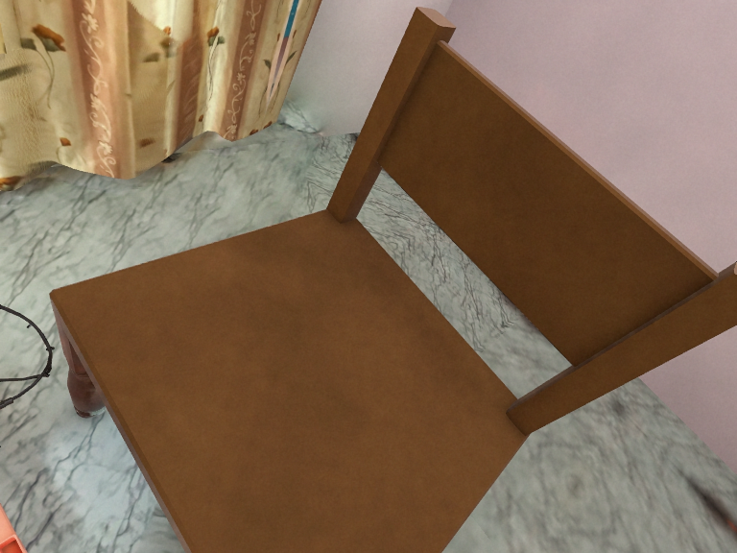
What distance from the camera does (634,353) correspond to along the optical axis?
564mm

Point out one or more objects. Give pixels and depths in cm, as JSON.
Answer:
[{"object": "wooden chair", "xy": [337, 444], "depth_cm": 59.7}]

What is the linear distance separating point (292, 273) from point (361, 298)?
13.4 cm

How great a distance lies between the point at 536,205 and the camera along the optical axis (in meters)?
0.61

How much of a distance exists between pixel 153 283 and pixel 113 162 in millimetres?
642

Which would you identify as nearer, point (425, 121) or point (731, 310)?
point (731, 310)

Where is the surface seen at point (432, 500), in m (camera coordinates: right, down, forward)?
(0.091, 0.319, 0.601)

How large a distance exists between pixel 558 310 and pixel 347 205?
1.443ft

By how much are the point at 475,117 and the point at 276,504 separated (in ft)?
1.94

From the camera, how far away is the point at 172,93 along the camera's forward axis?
3.584 ft

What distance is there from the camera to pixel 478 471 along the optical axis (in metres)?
0.66

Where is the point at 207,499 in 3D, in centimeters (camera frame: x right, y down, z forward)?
(-18.8, 26.1, 49.5)

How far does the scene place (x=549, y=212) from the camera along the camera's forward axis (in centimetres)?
59.6

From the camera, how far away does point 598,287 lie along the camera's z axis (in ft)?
1.92

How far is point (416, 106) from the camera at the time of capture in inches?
27.07

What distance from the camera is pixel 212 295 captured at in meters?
0.66

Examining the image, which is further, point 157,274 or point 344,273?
point 344,273

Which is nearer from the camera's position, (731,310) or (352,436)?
(731,310)
